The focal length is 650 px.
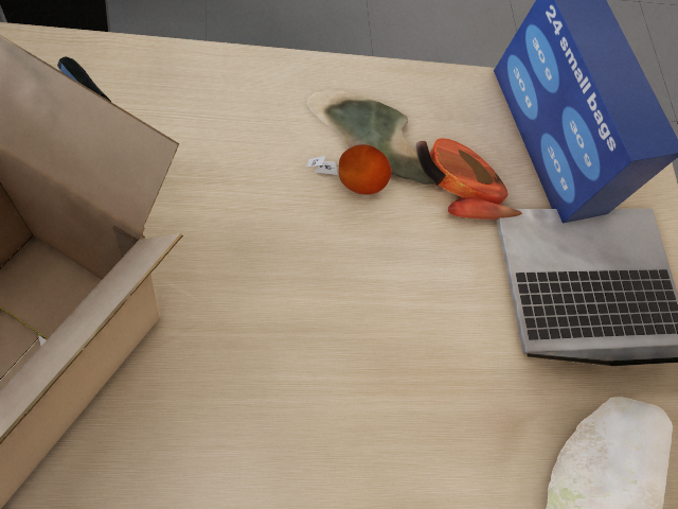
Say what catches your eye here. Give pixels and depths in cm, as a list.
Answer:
- open laptop [558, 298]: 96.5 cm
- blue package [555, 109]: 98.4 cm
- red ball [366, 178]: 93.8 cm

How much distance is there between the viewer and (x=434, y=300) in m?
0.944

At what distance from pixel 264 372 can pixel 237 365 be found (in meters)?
0.036

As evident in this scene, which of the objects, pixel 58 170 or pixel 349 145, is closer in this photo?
pixel 58 170

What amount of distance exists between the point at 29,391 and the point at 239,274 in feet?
1.410

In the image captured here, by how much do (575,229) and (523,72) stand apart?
263 millimetres

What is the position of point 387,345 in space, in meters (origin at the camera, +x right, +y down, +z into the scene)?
(0.067, 0.125, 0.906)

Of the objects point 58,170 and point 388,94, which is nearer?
point 58,170

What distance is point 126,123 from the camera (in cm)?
59.4

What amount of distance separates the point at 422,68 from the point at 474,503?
2.256ft

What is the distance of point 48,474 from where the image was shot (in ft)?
2.526

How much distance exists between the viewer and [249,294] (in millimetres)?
899

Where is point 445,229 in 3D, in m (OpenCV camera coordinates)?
(0.162, -0.038, 0.993)

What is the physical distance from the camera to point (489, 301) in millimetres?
959

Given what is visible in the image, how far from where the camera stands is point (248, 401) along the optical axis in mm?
843

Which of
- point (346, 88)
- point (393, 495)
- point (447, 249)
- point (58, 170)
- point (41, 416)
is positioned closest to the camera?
point (58, 170)

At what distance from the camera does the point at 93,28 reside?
195.7cm

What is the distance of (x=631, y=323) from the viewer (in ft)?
3.193
